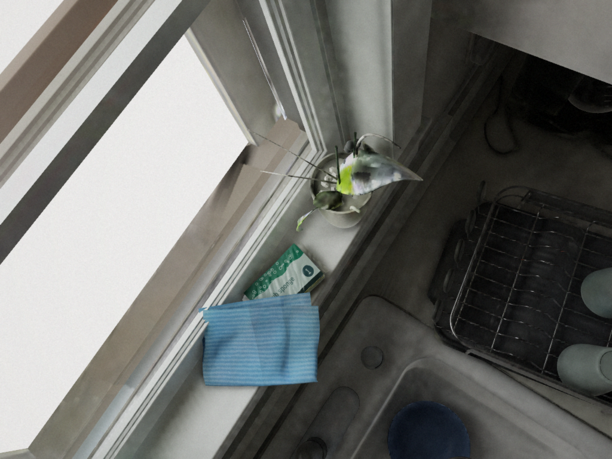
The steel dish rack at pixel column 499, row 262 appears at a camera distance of 93 centimeters.
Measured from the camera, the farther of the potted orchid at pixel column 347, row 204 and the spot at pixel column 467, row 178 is the spot at pixel column 467, row 178.
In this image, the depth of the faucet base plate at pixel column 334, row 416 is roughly 89 centimeters.
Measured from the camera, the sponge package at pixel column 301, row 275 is 72 centimeters away.
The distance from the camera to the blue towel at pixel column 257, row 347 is 70 centimeters.
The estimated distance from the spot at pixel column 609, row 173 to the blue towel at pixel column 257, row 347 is 80 centimeters.
